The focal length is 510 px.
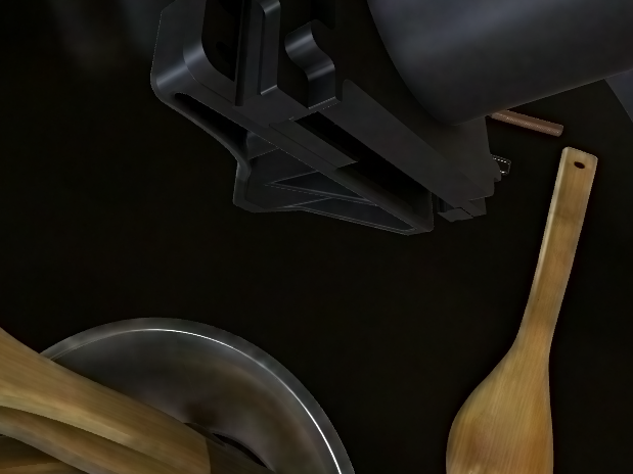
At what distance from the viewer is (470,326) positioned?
381mm

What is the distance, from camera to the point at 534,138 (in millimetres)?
476

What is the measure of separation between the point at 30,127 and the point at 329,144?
1.399ft

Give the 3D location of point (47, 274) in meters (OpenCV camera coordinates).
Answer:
(-0.204, 0.028, 0.365)

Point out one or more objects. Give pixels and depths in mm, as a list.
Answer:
- wooden salad fork [487, 446]: 332 mm

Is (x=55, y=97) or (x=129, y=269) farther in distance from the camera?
(x=55, y=97)

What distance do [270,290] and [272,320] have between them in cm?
2.2

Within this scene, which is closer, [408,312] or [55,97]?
[408,312]

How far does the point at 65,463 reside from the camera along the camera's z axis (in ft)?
0.600

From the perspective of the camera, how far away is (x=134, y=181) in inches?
16.30

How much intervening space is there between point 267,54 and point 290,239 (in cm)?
32.0

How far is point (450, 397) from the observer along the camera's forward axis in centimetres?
35.4

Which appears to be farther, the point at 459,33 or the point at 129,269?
the point at 129,269

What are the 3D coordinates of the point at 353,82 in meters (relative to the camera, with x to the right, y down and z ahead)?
(0.006, -0.027, 0.088)

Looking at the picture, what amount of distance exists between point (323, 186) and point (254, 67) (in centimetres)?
7.9

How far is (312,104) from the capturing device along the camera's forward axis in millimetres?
85

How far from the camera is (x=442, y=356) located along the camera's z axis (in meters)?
0.368

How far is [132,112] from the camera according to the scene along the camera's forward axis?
452mm
